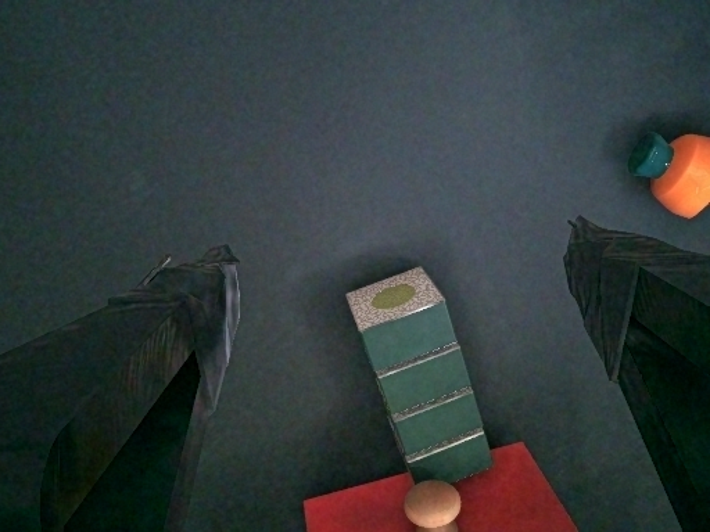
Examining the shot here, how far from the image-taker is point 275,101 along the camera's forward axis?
311mm

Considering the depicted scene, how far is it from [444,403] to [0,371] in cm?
26.1

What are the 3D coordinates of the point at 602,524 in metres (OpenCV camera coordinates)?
(0.139, 0.145, 0.435)

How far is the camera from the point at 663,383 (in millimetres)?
122

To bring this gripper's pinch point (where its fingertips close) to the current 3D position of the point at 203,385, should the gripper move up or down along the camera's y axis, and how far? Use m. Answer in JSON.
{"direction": "down", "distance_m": 0.023}

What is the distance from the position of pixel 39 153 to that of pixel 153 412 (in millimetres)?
211

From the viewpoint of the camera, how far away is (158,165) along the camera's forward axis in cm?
31.3

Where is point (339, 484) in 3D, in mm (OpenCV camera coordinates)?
(-8, 110, 391)

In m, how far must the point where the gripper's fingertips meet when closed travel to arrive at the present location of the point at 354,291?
0.198

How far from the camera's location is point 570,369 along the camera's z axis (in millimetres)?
389

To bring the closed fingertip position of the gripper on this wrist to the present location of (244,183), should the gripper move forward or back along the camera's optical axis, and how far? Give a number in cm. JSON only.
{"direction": "forward", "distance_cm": 17.1}

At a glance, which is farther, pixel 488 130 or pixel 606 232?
pixel 488 130

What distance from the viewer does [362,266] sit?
0.346 meters

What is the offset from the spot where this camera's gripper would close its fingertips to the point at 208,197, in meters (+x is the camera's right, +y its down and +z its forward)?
(-0.069, -0.025, 0.170)

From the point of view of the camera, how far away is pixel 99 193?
1.026ft

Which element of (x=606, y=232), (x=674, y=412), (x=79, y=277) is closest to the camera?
(x=674, y=412)

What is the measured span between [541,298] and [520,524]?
4.09 inches

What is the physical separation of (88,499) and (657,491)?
15.41 inches

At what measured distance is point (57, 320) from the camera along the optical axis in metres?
0.330

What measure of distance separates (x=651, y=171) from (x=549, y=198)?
44 mm

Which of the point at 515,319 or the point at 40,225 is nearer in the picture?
the point at 40,225

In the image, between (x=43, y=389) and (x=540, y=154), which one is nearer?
(x=43, y=389)

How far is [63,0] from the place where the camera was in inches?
11.15

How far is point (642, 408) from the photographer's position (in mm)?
125

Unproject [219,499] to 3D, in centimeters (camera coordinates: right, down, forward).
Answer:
(-6.7, 11.5, 38.1)

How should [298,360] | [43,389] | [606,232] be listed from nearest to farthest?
[43,389]
[606,232]
[298,360]

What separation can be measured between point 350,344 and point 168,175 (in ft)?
0.373
